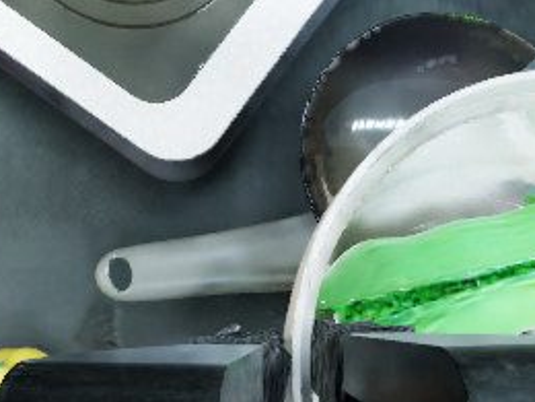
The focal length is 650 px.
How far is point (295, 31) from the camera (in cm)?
24.9
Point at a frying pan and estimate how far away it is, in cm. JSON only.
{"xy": [161, 266], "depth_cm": 22.6}
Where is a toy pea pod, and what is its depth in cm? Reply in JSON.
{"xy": [369, 264], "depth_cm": 15.2}
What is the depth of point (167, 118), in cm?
23.9
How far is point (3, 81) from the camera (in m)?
0.27
